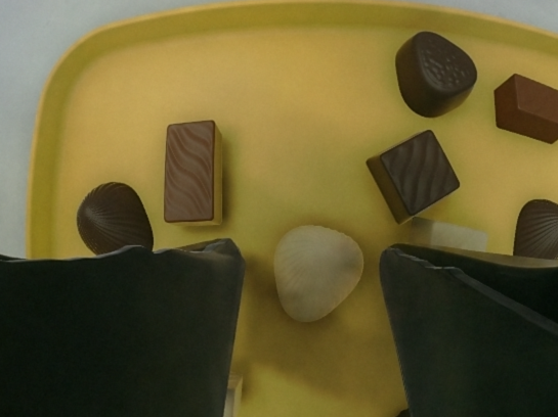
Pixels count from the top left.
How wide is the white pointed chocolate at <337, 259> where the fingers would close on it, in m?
0.031 m
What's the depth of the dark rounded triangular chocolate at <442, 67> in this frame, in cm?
About 10.6 cm from the camera.
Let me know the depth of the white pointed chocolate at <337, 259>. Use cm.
Somewhere near 10.4 cm.
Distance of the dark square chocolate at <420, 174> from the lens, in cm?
I'd say 10.7 cm.
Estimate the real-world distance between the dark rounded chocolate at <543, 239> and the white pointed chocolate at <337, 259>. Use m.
roughly 0.088 m
